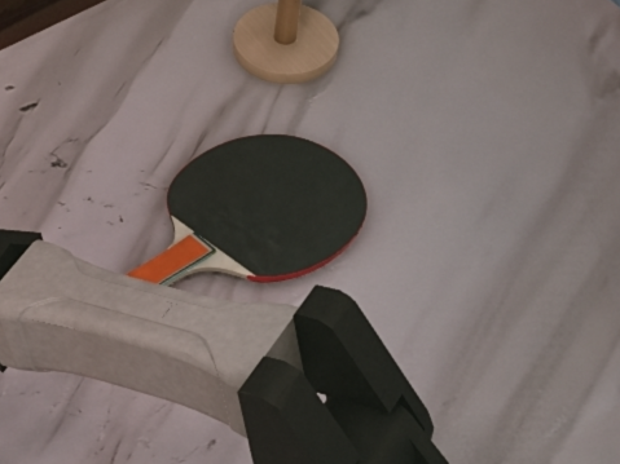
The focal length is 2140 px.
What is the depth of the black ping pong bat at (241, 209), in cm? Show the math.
True size ≈ 16.0 cm
Endpoints: (168, 212), (367, 204)
Size in pixels = sqrt((367 - 168)^2 + (212 - 204)^2) = 199 px
Depth = focal length * true size / size in pixels = 2140 * 16.0 / 199 = 172.1 cm
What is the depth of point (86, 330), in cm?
121.7
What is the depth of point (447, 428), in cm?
157.9
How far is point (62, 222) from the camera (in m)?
1.72
